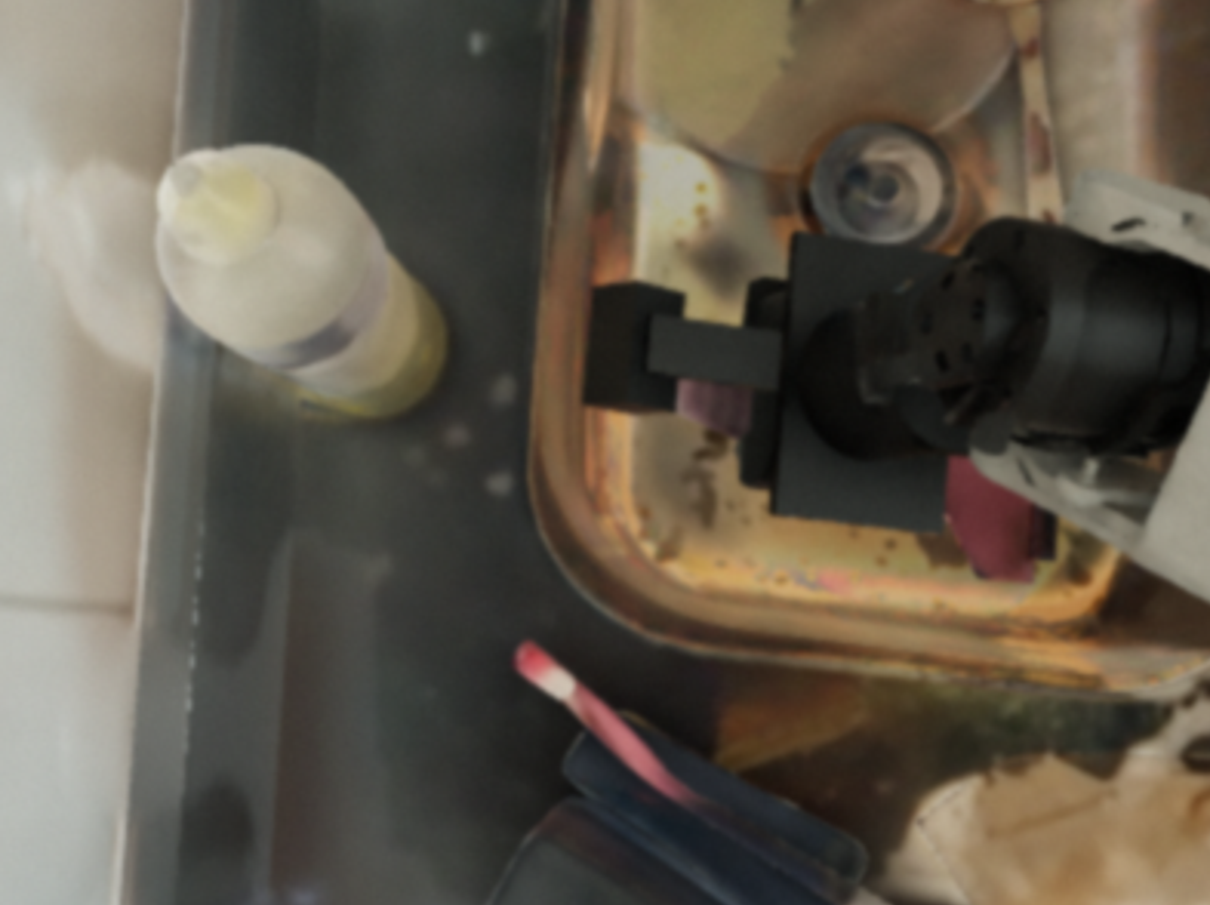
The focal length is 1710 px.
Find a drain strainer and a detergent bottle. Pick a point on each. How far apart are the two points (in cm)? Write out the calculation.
Drain strainer: at (906, 173), depth ≈ 83.6 cm
Detergent bottle: at (275, 297), depth ≈ 48.5 cm
Difference across the image ≈ 30.0 cm
Depth difference = 83.6 − 48.5 = 35.1 cm
Distance = √(difference across the image² + depth difference²) = √(30.0² + 35.1²) = 46.2 cm
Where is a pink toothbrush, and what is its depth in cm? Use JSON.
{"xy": [537, 669], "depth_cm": 57.9}
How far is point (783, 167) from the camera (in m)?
0.84
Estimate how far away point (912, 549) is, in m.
0.80
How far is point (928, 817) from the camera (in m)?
0.64
